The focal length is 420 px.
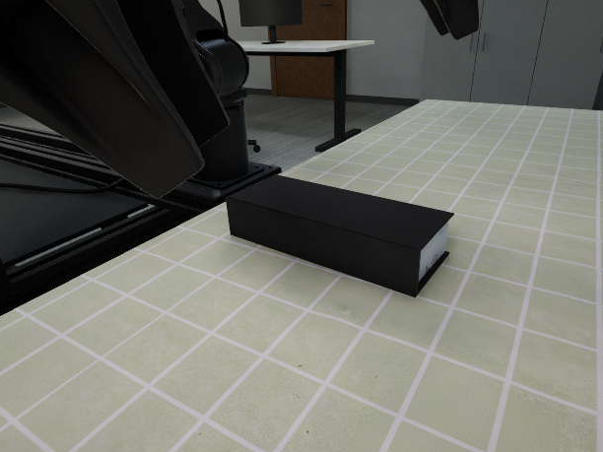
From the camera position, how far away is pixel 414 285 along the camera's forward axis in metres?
0.272

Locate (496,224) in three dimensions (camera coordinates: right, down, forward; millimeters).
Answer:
(170, -2, 369)

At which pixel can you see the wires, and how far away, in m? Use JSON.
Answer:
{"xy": [15, 186], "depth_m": 0.598}

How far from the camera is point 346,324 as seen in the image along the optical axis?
0.254 meters

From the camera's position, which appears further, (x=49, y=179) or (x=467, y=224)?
(x=49, y=179)

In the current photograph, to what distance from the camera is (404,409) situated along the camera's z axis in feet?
0.655

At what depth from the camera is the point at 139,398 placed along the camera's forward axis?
0.693 feet

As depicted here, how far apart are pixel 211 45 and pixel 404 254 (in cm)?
31.4

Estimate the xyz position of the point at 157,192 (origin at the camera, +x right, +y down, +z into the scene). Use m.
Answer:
(-0.049, -0.011, 0.143)

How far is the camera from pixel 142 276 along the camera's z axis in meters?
0.312

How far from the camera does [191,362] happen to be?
0.761 feet

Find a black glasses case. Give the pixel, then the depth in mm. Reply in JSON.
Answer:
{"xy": [407, 260], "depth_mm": 268}

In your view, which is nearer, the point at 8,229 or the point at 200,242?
the point at 200,242

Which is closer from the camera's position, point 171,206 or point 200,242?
point 200,242

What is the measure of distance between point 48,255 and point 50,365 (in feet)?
0.798

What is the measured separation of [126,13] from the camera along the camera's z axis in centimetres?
18.0

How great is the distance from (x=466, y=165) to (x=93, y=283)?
42.0cm

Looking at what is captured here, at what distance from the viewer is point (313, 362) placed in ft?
0.748

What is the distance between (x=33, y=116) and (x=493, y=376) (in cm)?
22.7
